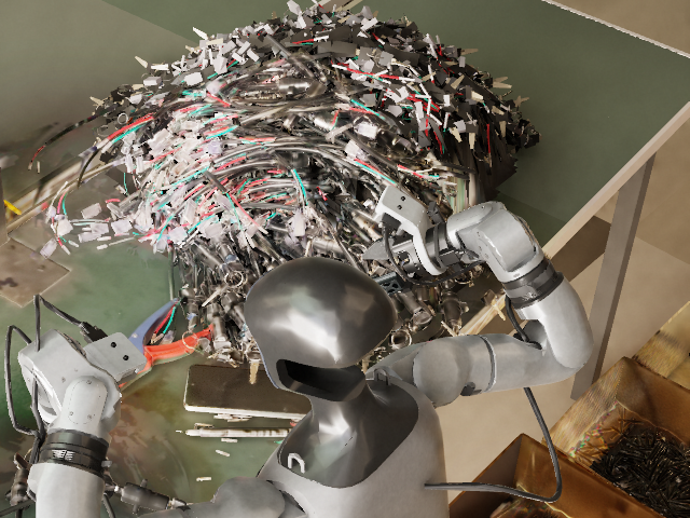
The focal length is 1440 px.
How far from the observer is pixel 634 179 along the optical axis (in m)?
2.668

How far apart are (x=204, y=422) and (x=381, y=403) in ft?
1.429

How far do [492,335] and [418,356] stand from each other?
4.54 inches

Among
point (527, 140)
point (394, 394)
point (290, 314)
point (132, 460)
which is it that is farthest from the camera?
point (527, 140)

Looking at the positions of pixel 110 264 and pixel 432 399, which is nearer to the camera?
pixel 432 399

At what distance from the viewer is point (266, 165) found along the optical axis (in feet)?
6.412

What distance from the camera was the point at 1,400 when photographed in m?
1.817

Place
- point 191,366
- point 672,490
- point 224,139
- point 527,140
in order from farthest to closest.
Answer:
point 672,490 → point 527,140 → point 224,139 → point 191,366

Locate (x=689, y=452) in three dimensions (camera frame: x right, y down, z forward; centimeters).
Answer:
(66.6, 37.4, 277.8)

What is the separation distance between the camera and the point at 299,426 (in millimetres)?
1464

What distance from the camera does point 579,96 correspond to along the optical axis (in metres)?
2.453

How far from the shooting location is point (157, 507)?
167.7 cm

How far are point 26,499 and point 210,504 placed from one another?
15.31 inches

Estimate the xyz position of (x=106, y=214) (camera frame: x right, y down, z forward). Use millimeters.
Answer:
(-352, -66, 2120)

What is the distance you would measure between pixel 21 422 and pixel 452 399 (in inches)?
22.75

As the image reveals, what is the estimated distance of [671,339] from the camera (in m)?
3.007

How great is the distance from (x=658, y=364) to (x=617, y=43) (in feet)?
2.486

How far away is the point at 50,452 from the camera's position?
51.79 inches

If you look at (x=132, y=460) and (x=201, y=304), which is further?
(x=201, y=304)

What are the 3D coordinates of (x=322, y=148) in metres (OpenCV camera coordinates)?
(-0.030, -0.151, 1.960)

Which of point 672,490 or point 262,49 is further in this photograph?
point 672,490

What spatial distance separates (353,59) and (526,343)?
1.846 feet

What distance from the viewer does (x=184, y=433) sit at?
1796mm
